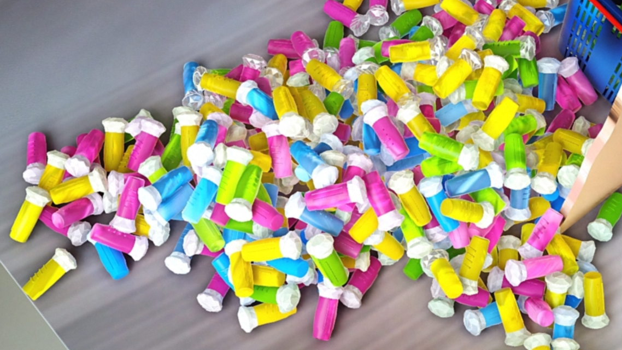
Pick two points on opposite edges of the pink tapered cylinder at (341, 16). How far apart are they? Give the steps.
Actual span: about 5.7 cm
Edges: (323, 8), (368, 28)
Span in pixels = sqrt((368 - 323)^2 + (28 - 8)^2) = 49 px
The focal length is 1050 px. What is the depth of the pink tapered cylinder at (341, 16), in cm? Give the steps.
Depth = focal length * actual span / span in pixels = 1050 * 5.7 / 49 = 122.1 cm
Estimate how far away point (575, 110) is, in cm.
114.9
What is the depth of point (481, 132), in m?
1.021
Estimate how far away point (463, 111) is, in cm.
108.4
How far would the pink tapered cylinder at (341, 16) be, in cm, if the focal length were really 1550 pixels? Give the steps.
Depth = focal length * actual span / span in pixels = 1550 * 5.7 / 49 = 180.3 cm
